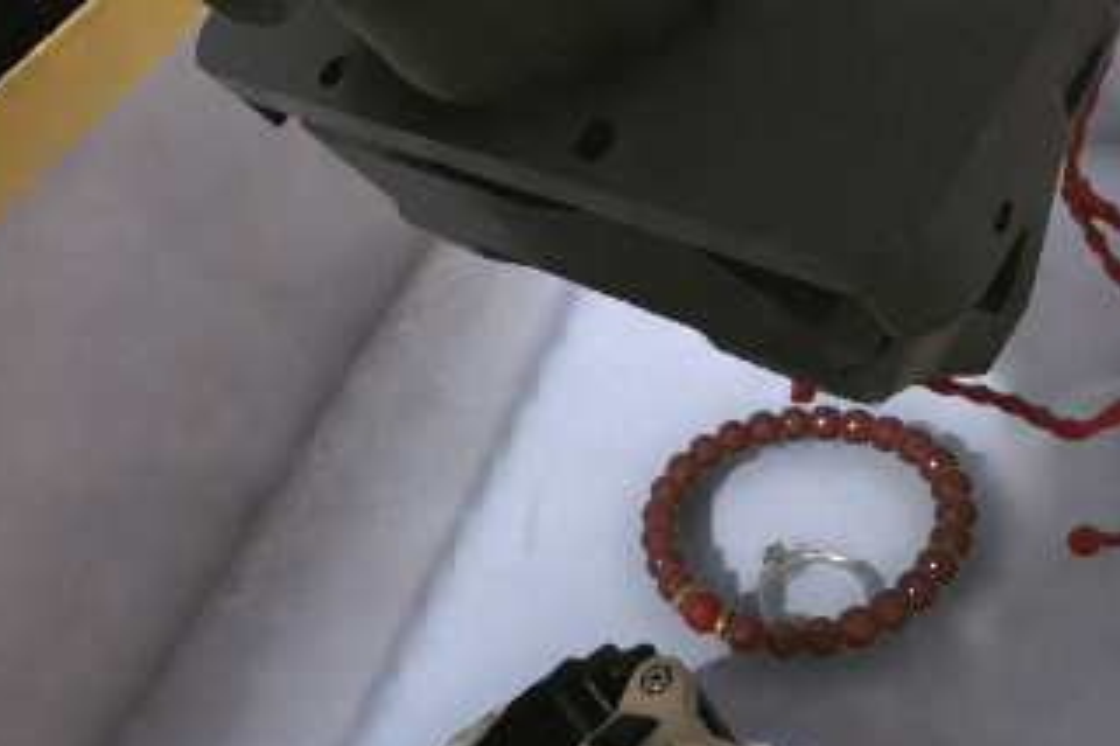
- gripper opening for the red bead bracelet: 5.9 centimetres
